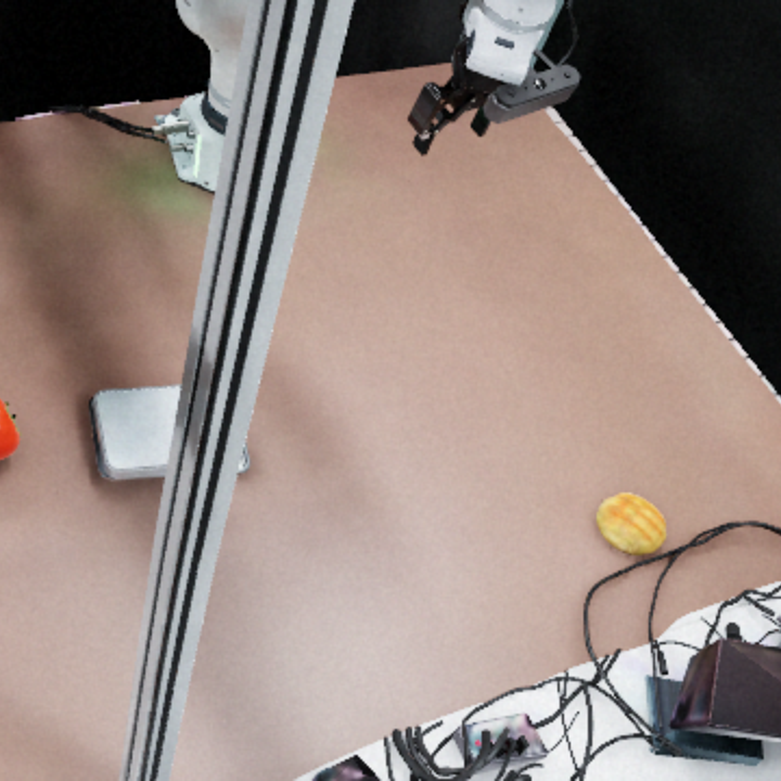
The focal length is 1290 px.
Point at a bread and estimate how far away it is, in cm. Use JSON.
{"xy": [621, 519], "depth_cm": 180.3}
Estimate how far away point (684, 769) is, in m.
1.604
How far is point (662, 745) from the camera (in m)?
1.596
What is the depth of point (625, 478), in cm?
189.3
